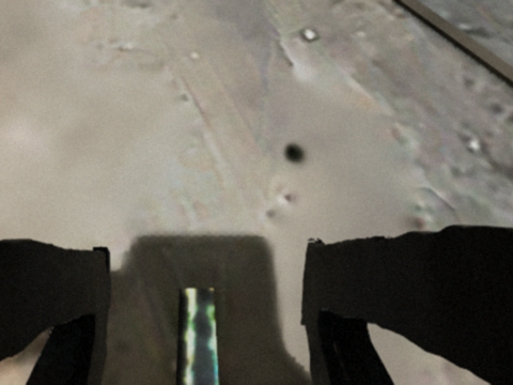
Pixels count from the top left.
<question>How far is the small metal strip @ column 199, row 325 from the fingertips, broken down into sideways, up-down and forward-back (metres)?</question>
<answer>left 0.001 m, down 0.027 m and forward 0.031 m</answer>
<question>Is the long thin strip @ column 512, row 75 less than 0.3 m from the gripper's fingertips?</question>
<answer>yep</answer>
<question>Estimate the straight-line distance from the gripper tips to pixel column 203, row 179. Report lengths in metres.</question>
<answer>0.068 m</answer>
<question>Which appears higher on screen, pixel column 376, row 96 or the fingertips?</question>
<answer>pixel column 376, row 96</answer>
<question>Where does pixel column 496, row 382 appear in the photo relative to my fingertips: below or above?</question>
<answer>below</answer>
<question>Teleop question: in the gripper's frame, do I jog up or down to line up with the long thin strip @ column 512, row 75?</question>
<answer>up</answer>
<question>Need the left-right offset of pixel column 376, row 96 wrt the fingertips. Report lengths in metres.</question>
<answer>right 0.066 m</answer>
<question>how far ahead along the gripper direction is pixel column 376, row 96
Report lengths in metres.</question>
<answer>0.093 m</answer>
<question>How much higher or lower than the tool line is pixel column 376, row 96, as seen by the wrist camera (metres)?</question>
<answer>up 0.029 m</answer>
